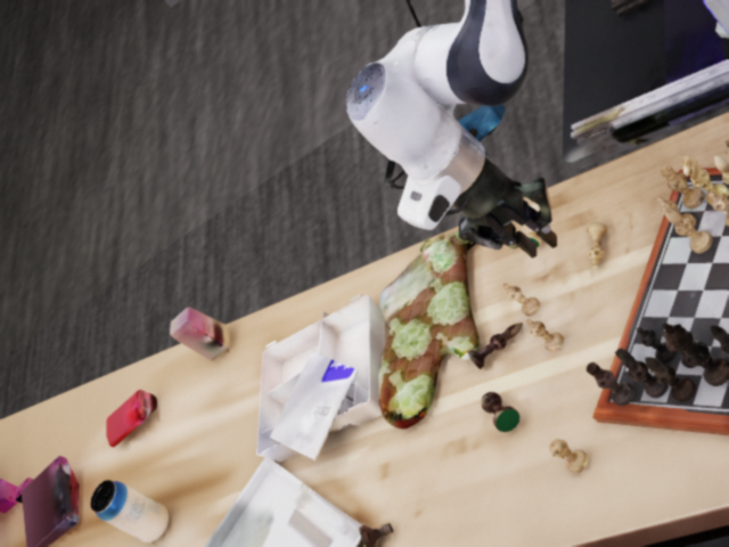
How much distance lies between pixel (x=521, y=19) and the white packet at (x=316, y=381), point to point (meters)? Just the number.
0.73
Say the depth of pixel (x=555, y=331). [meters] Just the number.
2.09
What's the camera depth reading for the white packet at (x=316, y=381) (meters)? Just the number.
2.31
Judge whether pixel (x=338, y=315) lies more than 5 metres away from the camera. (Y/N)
N
